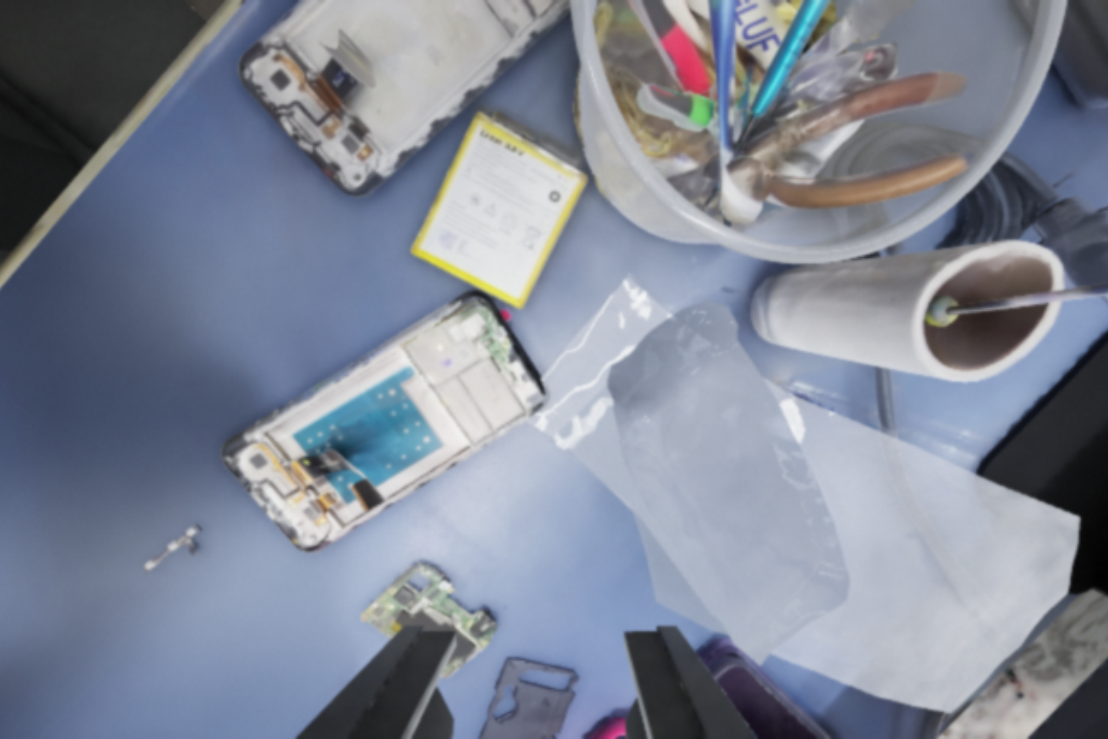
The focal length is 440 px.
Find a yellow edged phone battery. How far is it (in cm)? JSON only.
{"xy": [518, 190], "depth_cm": 20.9}
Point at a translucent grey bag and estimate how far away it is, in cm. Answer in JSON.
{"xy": [713, 431], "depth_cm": 21.3}
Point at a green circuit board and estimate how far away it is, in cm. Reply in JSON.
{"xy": [416, 613], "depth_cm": 24.2}
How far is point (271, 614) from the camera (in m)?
0.235
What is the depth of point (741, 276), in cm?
23.8
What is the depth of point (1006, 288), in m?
0.155
